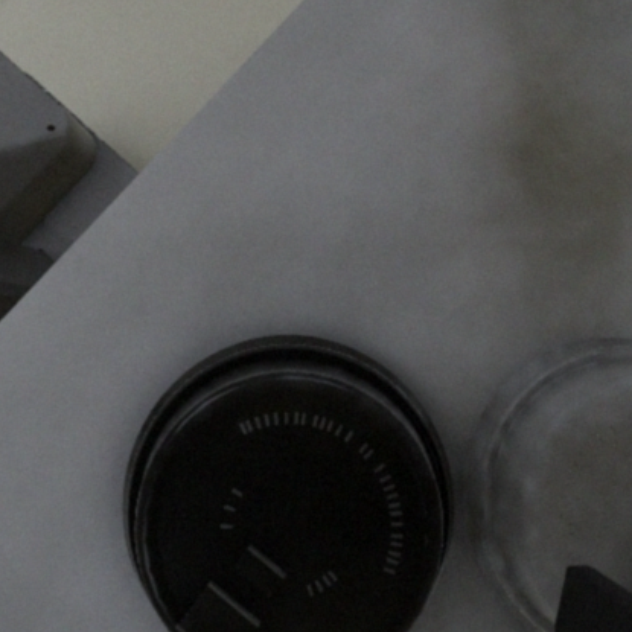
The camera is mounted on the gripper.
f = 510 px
Checking the spot at (616, 478) against the spot at (279, 369), the one nearer my gripper is the spot at (279, 369).
To line the gripper up with the black lid at (326, 542), it needs to move 12 millimetres to the right.
Along the gripper's pointing direction, the black lid at (326, 542) lies ahead of the fingertips by 31 millimetres.
